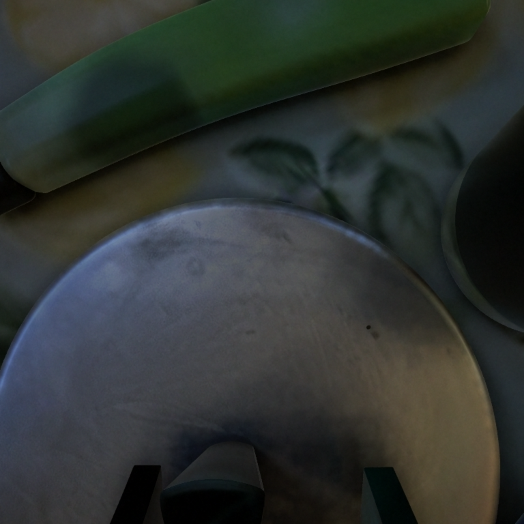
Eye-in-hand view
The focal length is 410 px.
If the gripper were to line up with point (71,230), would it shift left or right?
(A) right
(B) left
B
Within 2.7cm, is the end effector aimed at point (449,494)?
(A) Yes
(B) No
B
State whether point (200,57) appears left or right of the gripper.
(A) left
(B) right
A
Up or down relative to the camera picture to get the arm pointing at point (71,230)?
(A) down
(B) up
B
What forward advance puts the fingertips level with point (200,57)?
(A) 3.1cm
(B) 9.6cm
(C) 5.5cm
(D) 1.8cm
C
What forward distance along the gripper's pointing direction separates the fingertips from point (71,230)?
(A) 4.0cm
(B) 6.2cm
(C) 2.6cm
B
